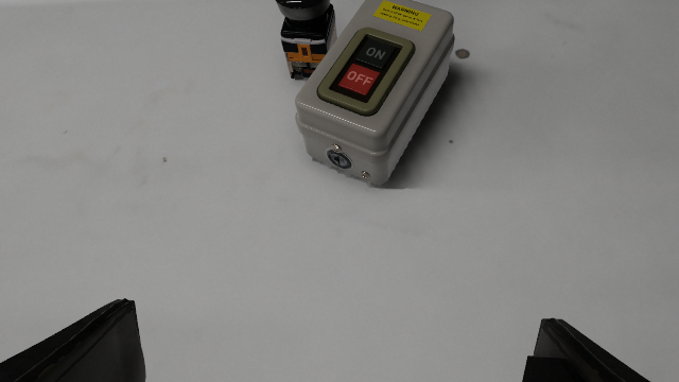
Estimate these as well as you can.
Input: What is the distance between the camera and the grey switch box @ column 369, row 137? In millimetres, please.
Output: 251 millimetres
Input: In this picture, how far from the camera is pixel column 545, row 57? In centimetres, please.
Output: 32.9 centimetres
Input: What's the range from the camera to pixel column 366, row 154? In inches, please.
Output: 10.3 inches
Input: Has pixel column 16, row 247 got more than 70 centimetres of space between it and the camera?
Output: no
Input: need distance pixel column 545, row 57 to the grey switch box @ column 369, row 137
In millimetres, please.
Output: 153 millimetres
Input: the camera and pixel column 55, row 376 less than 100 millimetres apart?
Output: yes
